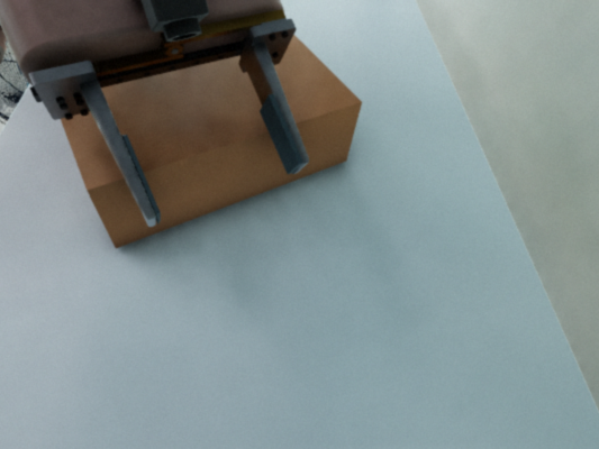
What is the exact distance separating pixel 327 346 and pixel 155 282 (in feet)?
0.369

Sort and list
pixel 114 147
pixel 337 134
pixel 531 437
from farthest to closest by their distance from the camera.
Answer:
pixel 337 134 → pixel 531 437 → pixel 114 147

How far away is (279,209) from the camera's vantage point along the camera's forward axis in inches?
11.40

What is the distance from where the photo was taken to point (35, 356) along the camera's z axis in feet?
0.702

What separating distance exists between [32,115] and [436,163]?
336mm

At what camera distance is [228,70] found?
28.6 centimetres

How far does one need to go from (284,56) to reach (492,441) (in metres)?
0.283

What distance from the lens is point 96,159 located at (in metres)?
0.224

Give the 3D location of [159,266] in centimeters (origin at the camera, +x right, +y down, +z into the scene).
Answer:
(-9.0, 2.7, 25.3)

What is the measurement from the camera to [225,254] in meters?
0.263

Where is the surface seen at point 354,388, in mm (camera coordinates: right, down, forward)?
(30, 91, 221)

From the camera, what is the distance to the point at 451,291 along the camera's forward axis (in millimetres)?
263

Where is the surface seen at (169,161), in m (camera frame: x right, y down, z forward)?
(-0.075, -0.037, 0.229)

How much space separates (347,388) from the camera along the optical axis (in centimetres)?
22.0

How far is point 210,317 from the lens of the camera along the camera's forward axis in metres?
0.237

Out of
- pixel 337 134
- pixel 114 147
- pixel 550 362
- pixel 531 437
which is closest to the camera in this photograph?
pixel 114 147

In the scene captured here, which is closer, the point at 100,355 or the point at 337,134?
the point at 100,355

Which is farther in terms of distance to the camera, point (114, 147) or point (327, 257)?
point (327, 257)

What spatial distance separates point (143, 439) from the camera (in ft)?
0.644

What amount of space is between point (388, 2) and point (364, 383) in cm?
46.3

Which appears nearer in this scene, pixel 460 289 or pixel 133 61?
pixel 133 61

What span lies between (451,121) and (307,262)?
0.208m

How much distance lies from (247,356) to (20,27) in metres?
0.196
